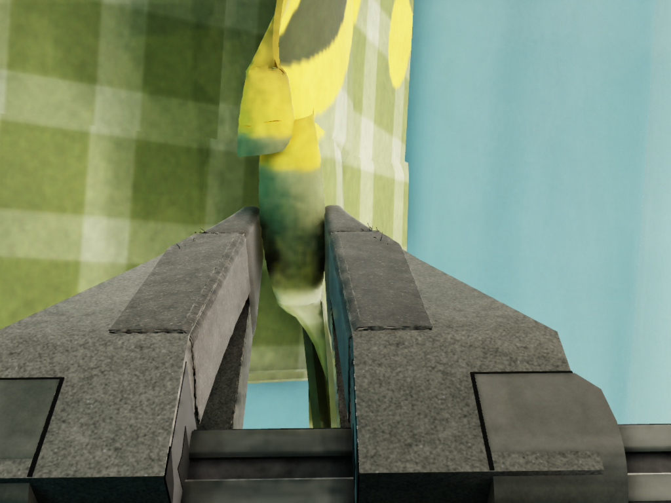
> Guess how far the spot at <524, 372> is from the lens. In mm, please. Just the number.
90
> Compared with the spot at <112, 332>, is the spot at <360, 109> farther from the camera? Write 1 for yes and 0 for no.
1
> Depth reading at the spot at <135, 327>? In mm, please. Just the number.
96
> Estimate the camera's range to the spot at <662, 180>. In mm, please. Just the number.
411
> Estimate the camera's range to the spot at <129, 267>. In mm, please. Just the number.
244
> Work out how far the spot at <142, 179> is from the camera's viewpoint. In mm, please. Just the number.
245
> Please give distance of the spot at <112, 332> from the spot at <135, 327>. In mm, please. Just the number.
3
